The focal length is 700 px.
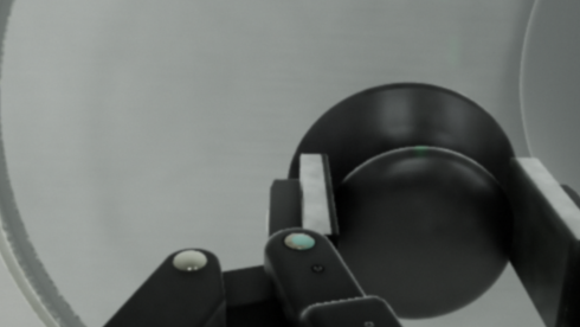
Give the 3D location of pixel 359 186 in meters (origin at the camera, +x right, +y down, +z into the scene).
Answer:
(0.015, 0.005, 0.152)

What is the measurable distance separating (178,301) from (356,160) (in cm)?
7.6

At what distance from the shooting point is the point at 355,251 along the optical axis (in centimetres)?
15.7

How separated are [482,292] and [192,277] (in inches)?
3.18

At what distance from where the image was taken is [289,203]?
0.480 ft

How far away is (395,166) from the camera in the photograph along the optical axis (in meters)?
0.15

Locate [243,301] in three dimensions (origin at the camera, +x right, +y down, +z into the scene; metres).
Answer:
(-0.008, 0.022, 0.115)

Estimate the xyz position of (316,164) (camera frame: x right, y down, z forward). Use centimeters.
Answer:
(0.6, 0.0, 15.3)

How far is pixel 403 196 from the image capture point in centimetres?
15.1

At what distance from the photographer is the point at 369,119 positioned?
0.17 m

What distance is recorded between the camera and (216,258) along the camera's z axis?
0.11 meters

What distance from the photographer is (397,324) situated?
93mm

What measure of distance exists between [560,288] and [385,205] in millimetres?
38

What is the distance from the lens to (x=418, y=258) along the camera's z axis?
157 mm

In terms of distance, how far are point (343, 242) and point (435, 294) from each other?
0.02 m

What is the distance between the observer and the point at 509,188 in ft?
0.53
